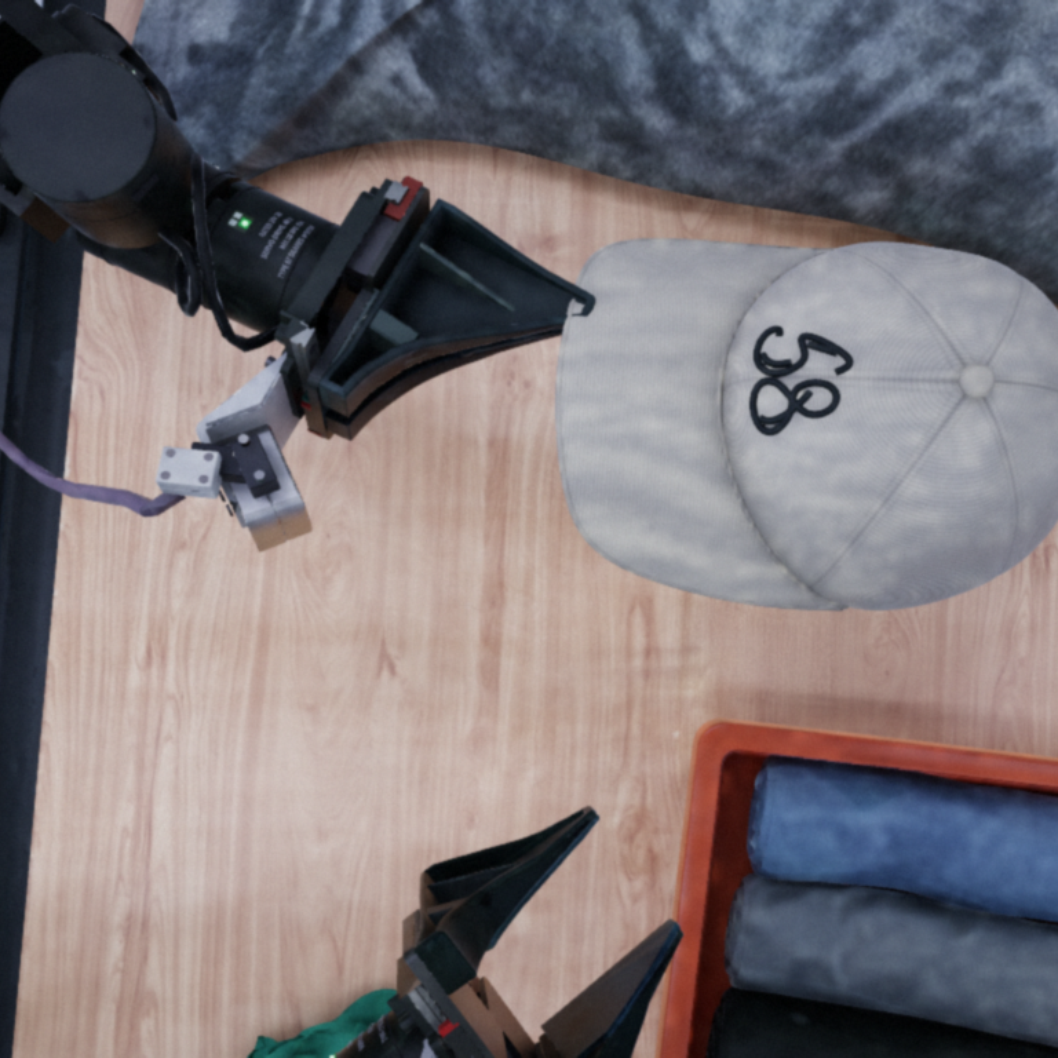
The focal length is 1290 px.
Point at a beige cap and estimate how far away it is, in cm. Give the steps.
Location: (846, 424)
Edge pixels: (819, 609), (826, 248)
Size in the image = sqrt((826 - 819)^2 + (609 - 248)^2) = 361 px
Physical size ≈ 17.0 cm
Depth = focal length * physical size / size in the image = 1290 * 17.0 / 361 = 60.7 cm
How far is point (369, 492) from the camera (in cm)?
80.8
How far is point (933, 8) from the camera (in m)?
0.70
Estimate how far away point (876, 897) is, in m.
0.77
